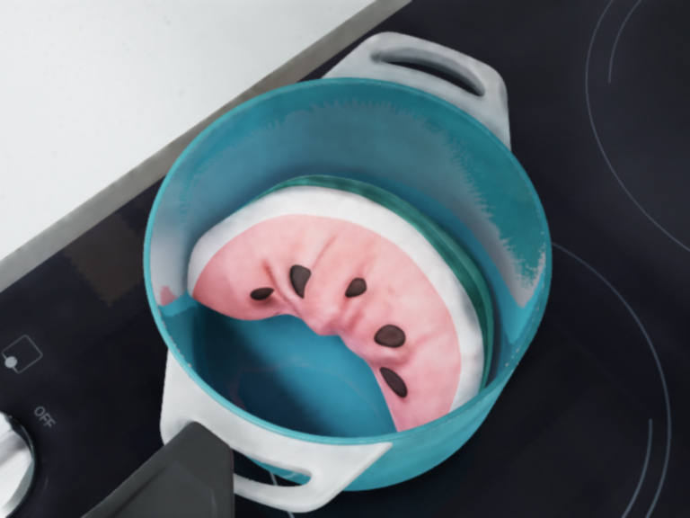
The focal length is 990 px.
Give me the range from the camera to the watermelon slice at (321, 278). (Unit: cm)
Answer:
around 31.3 centimeters
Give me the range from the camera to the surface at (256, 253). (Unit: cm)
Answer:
around 31.4 centimeters
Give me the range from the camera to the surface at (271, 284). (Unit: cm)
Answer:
around 31.5 centimeters
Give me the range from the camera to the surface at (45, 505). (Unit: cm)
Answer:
around 32.7 centimeters
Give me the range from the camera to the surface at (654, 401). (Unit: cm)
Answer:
around 34.1 centimeters
